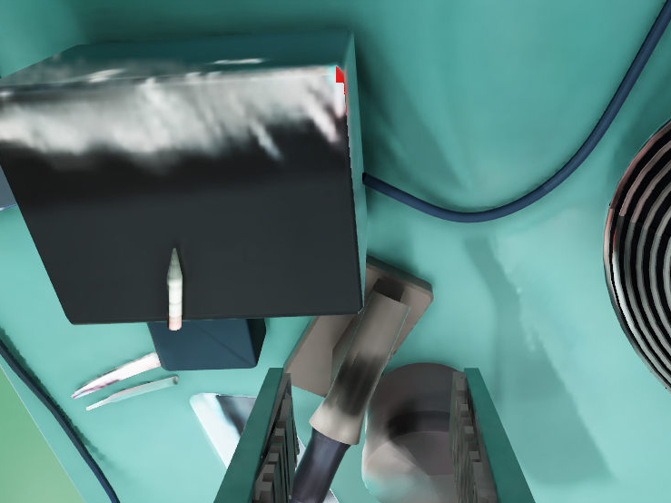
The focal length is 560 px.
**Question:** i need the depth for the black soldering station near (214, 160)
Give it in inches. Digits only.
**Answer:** 8.7

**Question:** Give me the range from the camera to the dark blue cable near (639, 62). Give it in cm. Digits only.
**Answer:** 27.2

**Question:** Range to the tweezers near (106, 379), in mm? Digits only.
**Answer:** 410

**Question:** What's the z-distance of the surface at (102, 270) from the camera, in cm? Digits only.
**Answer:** 25.2

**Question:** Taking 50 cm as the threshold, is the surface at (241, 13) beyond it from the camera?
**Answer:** no

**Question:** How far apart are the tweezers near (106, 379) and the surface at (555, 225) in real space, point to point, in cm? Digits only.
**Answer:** 32.3

